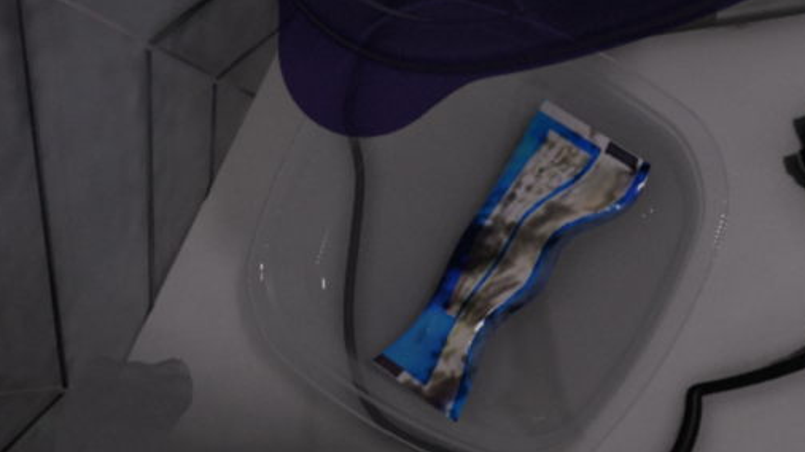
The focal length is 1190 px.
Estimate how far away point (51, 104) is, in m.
0.405
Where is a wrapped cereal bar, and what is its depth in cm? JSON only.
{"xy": [565, 153], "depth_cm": 47.6}
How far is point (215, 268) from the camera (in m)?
0.549
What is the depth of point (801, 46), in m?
0.472
